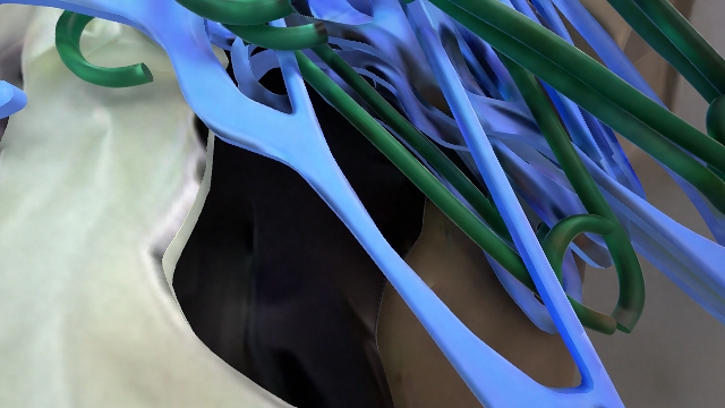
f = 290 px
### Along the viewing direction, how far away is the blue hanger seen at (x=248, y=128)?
4.2 in

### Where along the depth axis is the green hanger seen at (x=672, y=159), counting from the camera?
4.8 in

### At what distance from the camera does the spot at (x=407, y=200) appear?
6.2 in

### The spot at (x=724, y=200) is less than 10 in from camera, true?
yes

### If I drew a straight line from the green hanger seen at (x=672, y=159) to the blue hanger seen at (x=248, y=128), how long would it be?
6.9 in

